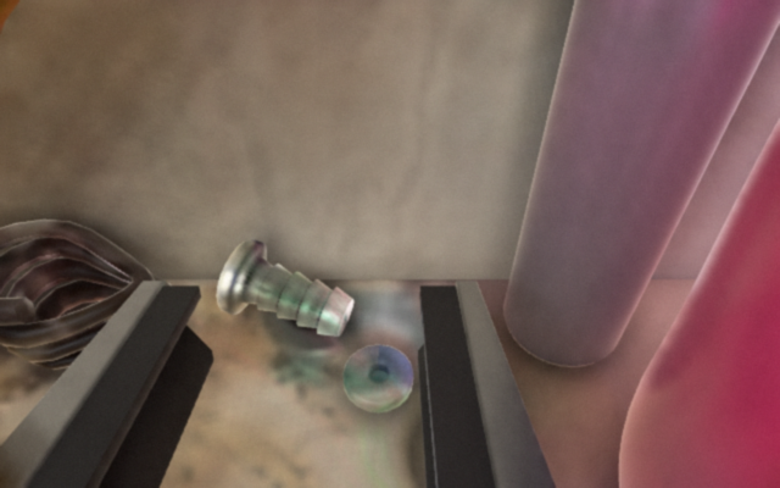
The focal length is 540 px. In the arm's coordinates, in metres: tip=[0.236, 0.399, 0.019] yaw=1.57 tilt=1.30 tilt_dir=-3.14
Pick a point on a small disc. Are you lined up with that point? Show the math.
Small disc: at (373, 369)
Spot straight below the gripper: (325, 388)
Offset right in the image: about 0.012 m
Offset up in the image: about 0.004 m
Image right, in the arm's axes = (cos(yaw), sin(yaw)) = (cos(1.57), sin(1.57)) = (0.001, 1.000)
Image up, in the arm's axes = (-sin(yaw), cos(yaw)) = (-1.000, 0.001)
Move = offset right * image right + offset up * image up = 0.012 * (0.001, 1.000) + 0.004 * (-1.000, 0.001) = (-0.004, 0.012) m
New position = tip + move = (0.236, 0.399) + (-0.004, 0.012) = (0.232, 0.411) m
Distance to move = sqrt((-0.004)^2 + 0.012^2) = 0.013 m
Lined up (within 0.02 m)? 0.013 < 0.02, so yes
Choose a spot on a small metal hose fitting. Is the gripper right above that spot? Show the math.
Small metal hose fitting: at (245, 267)
Spot straight below the gripper: (325, 388)
Offset right in the image: about -0.022 m
Offset up in the image: about 0.026 m
Image right, in the arm's axes = (cos(yaw), sin(yaw)) = (cos(1.57), sin(1.57)) = (0.001, 1.000)
Image up, in the arm's axes = (-sin(yaw), cos(yaw)) = (-1.000, 0.001)
Move = offset right * image right + offset up * image up = -0.022 * (0.001, 1.000) + 0.026 * (-1.000, 0.001) = (-0.026, -0.022) m
New position = tip + move = (0.236, 0.399) + (-0.026, -0.022) = (0.210, 0.377) m
Distance to move = sqrt((-0.026)^2 + (-0.022)^2) = 0.034 m
Lined up (within 0.02 m)? 0.034 >= 0.02, so no
